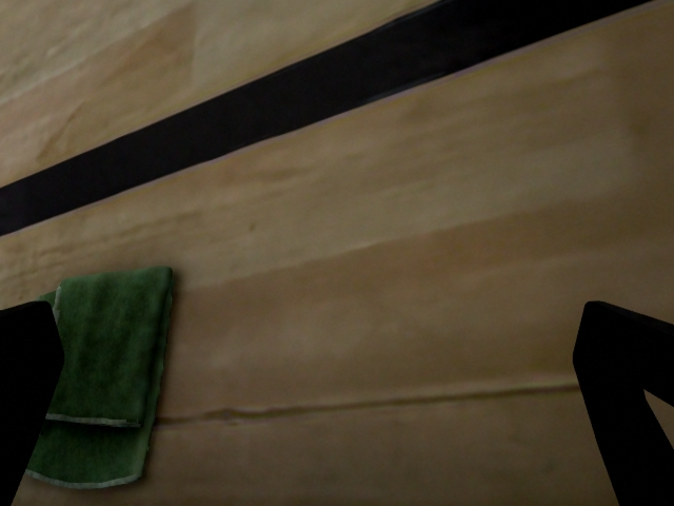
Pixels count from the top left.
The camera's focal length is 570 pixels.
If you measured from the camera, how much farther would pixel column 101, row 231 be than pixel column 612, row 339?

24.2 centimetres

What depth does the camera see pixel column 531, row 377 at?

19.5 centimetres

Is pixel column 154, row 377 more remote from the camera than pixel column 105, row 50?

no

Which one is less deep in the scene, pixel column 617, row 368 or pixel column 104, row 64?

pixel column 617, row 368

